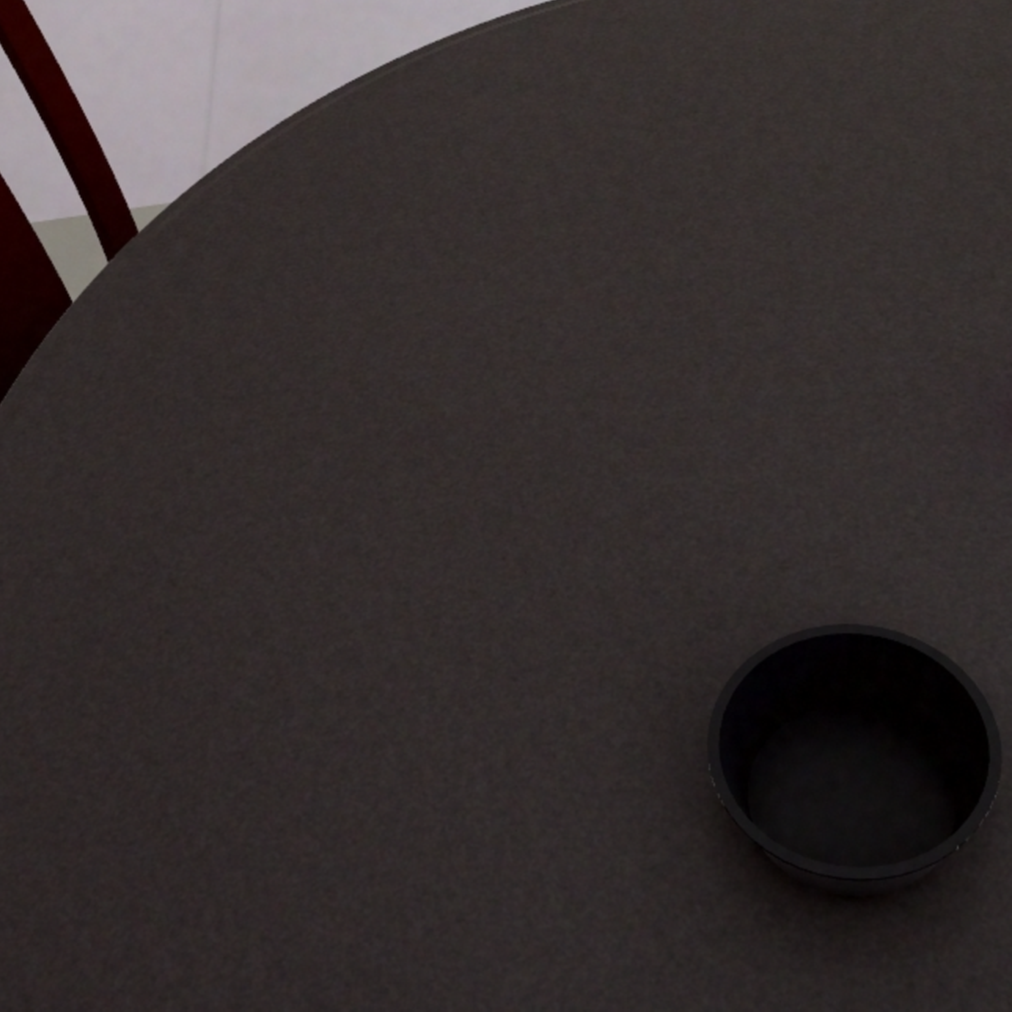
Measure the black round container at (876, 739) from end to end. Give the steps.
Actual span ≈ 17.0 cm
Edge pixels: (755, 653), (953, 851)
Apparent span = √((953 - 755)² + (851 - 653)²) = 280 px
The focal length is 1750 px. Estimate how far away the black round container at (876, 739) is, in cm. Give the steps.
Depth = focal length × actual span / apparent span = 1750 × 17.0 / 280 = 106.2 cm
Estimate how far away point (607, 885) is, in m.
1.078
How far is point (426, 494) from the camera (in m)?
1.302
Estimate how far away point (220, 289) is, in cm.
148.1
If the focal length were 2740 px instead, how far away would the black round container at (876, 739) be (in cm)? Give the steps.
Depth = focal length × actual span / apparent span = 2740 × 17.0 / 280 = 166.4 cm
